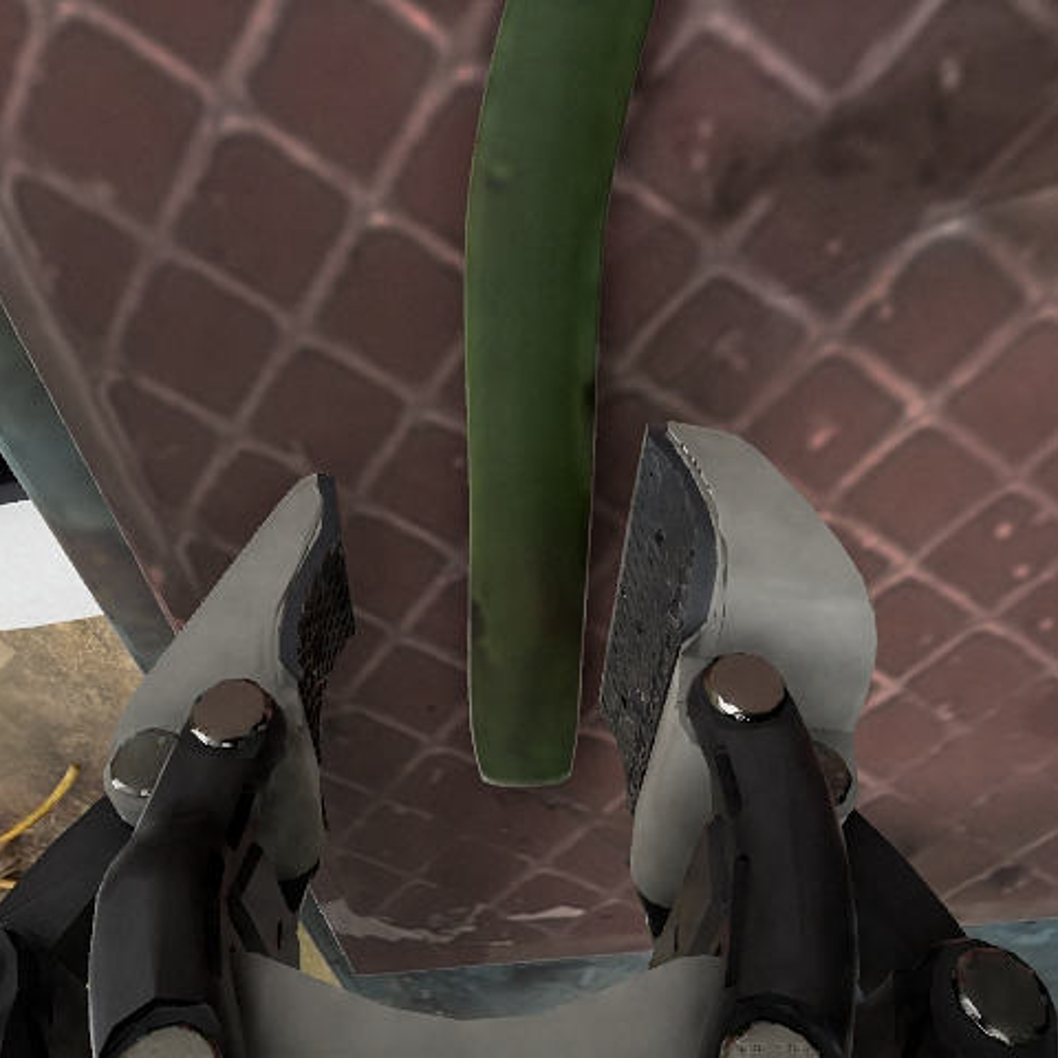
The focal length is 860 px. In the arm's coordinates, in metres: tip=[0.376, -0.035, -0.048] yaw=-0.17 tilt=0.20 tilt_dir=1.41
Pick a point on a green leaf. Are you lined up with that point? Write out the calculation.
Green leaf: at (560, 56)
Going straight down, the gripper lands at: (485, 456)
Offset right in the picture ≈ 0.009 m
Offset up in the picture ≈ 0.058 m
Picture right, in the arm's axes = (cos(yaw), sin(yaw)) = (cos(-0.17), sin(-0.17)) = (0.986, -0.169)
Picture up, in the arm's axes = (-sin(yaw), cos(yaw)) = (0.169, 0.986)
Move = offset right · picture right + offset up · picture up = 0.009 · (0.986, -0.169) + 0.058 · (0.169, 0.986) = (0.019, 0.056) m
Target = tip + move = (0.376, -0.035) + (0.019, 0.056) = (0.395, 0.021) m
Length of the move = √(0.019² + 0.056²) = 0.059 m
Lined up (within 0.02 m)? 0.059 ≥ 0.02, so no
